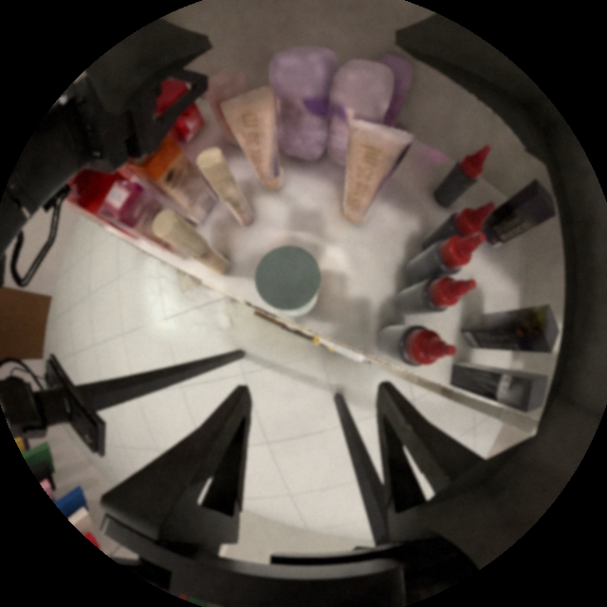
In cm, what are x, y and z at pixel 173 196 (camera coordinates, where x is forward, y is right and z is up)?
(15.7, -11.6, 9.5)

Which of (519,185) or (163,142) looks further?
(519,185)

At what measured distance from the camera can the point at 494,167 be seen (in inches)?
7.18

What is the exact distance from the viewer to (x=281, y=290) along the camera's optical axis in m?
0.134

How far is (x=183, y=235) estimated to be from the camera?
12.5 centimetres

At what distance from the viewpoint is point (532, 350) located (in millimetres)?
102

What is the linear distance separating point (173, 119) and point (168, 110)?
0.42 inches

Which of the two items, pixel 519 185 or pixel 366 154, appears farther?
pixel 519 185

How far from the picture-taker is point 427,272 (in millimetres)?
164

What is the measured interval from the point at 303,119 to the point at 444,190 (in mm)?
166

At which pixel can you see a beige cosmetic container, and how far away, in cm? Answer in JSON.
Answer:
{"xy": [244, 121], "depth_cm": 12.4}

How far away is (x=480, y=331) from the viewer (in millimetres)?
159

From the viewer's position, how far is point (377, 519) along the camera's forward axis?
0.262m

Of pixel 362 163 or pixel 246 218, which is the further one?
pixel 246 218

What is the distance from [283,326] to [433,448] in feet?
3.646

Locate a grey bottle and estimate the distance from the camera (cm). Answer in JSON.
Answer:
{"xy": [387, 346], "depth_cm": 16.4}

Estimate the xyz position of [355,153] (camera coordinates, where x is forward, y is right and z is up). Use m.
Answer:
(0.120, 0.034, 0.099)

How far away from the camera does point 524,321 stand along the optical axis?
0.106 m

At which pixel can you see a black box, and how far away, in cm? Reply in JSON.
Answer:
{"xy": [511, 212], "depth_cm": 14.0}
